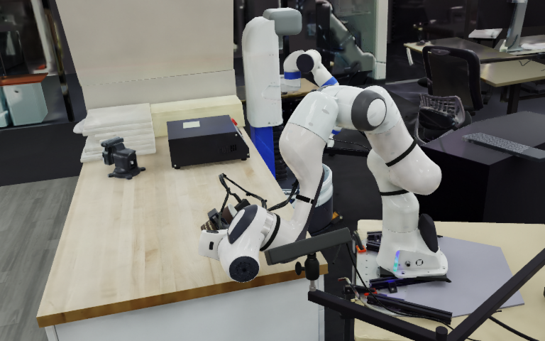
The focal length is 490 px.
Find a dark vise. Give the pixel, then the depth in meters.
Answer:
[111,157], 2.191 meters

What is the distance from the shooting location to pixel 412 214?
1.50 m

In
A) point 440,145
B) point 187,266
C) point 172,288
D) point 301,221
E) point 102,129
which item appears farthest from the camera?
point 440,145

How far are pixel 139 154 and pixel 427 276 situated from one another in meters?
1.47

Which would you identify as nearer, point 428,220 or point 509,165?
point 428,220

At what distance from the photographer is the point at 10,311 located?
2.73 metres

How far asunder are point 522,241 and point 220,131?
128.6cm

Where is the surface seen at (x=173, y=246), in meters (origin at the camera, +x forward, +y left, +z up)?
(1.602, 0.322, -0.246)

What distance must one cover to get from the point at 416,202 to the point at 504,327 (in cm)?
41.5

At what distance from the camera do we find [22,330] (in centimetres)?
257.6

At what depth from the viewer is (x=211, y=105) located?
104.01 inches

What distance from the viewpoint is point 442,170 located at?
100.28 inches

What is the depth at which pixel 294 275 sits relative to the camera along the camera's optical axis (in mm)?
1454

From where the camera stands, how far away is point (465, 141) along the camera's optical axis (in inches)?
104.10

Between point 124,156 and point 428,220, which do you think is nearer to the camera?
point 428,220

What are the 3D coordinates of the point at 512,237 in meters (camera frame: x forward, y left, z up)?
(1.777, -0.865, -0.242)

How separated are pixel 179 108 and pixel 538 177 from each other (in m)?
1.98

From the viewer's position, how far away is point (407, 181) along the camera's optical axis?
1.41 m

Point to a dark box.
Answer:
(189, 136)
